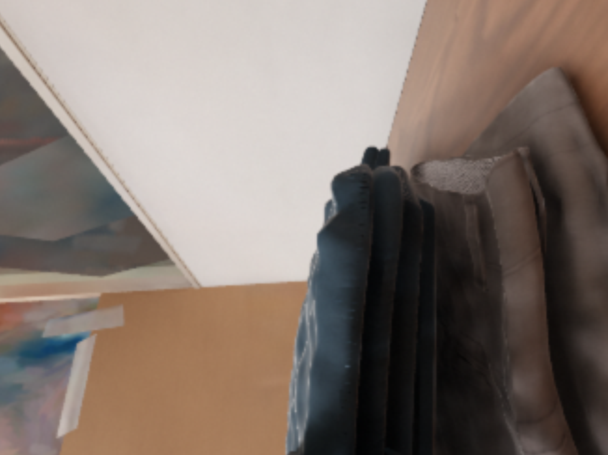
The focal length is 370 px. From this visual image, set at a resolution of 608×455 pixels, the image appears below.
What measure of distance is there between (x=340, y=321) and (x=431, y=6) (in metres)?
0.288

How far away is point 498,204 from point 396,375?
0.274ft

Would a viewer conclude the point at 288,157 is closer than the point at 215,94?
No

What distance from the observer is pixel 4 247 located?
2.426ft

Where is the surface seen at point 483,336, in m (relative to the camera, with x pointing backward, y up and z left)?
(-0.194, -0.052, -0.092)

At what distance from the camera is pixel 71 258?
80.3 cm

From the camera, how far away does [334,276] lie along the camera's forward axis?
5.13 inches

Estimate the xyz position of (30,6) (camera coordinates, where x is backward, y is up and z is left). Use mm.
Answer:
(-285, 187, 227)

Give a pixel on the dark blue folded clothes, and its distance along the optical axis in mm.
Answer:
[353,286], 129 mm

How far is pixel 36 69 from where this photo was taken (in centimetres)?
34.0

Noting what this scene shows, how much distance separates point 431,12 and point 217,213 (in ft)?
1.411

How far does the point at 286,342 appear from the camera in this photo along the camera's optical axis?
85.1cm

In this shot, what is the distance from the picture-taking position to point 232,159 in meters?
0.480

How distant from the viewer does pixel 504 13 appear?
193 millimetres

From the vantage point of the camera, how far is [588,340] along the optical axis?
14.7 cm

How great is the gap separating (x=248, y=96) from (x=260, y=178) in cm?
15.4
